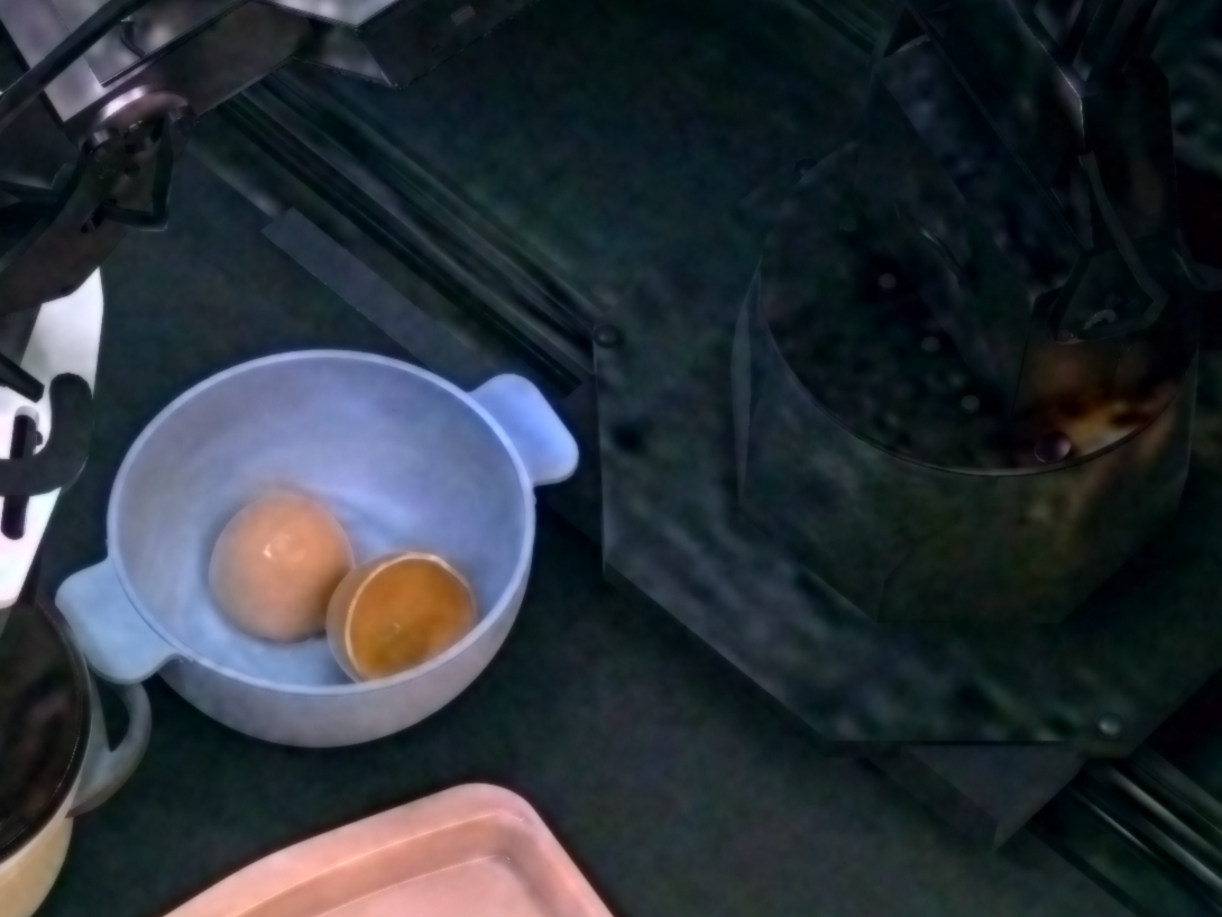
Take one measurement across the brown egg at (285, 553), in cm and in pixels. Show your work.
Real span ≈ 4.3 cm
Opposite edges: (247, 635), (311, 500)
Span in the image = √((311 - 247)² + (635 - 500)²) = 149 px
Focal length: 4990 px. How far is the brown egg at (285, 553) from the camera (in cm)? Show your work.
Distance from the camera = focal length · real span / span in the image = 4990 · 4.3 / 149 = 144.0 cm
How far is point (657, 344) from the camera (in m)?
1.462
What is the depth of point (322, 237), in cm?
152.9
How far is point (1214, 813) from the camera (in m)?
1.398
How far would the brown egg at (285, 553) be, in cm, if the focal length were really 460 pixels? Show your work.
Distance from the camera = focal length · real span / span in the image = 460 · 4.3 / 149 = 13.3 cm
